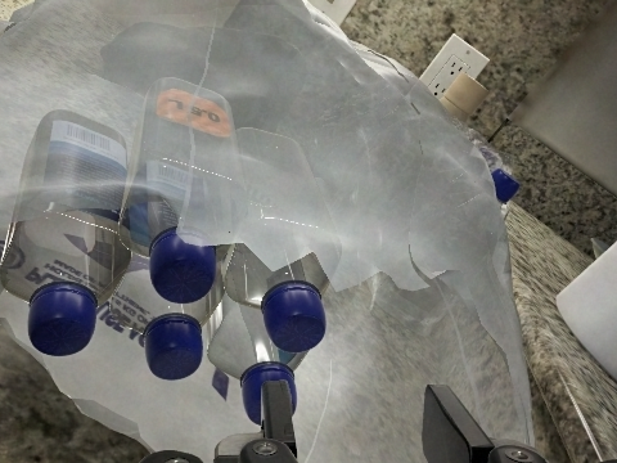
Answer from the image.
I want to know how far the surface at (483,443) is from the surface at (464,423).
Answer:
Roughly 0.9 centimeters.
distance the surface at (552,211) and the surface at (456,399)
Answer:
Roughly 86.7 centimeters.
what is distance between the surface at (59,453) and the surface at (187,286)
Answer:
Roughly 9.4 centimeters.
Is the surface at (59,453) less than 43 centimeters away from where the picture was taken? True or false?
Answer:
True.
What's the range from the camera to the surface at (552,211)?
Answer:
Roughly 93.0 centimeters.
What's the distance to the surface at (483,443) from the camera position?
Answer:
Roughly 12.8 centimeters.
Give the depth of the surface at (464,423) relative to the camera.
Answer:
Roughly 13.7 centimeters.
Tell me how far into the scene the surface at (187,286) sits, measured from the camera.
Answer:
Roughly 23.8 centimeters.
